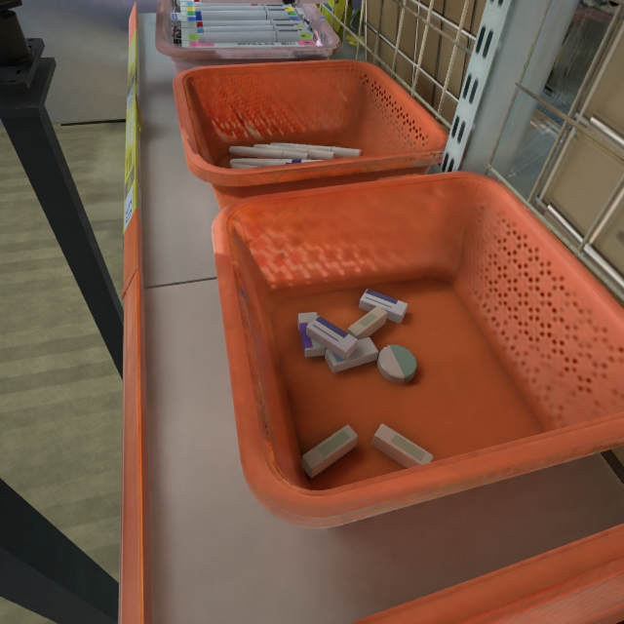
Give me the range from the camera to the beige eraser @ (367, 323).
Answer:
37.4 centimetres.
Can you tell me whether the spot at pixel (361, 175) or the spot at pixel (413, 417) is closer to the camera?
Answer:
The spot at pixel (413, 417).
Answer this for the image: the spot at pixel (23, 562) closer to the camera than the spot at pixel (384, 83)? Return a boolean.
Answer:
True
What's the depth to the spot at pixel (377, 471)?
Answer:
30.3 centimetres.
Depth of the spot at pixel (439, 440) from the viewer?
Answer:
32.0 centimetres.
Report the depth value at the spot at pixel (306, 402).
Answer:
33.8 centimetres.
